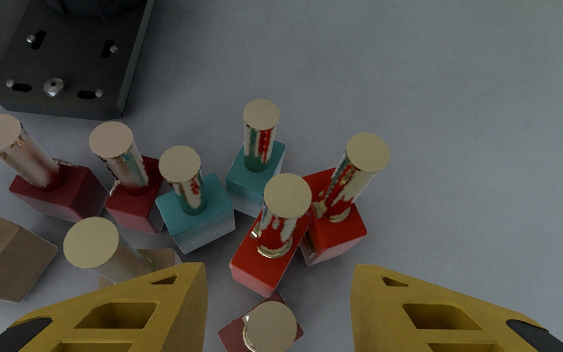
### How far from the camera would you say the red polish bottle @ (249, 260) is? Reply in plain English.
It's roughly 15.8 centimeters from the lens.

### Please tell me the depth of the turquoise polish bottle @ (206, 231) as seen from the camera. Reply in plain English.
I'd estimate 18.3 centimeters.

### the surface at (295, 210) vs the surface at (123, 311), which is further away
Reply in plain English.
The surface at (295, 210).

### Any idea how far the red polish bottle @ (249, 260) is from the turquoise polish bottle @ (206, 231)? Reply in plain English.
roughly 3.5 centimeters

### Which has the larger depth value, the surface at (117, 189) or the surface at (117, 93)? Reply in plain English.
Probably the surface at (117, 93).

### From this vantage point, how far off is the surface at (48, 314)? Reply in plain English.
It's 6.2 centimeters away.

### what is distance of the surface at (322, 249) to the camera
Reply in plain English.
The camera is 16.8 centimeters from the surface at (322, 249).

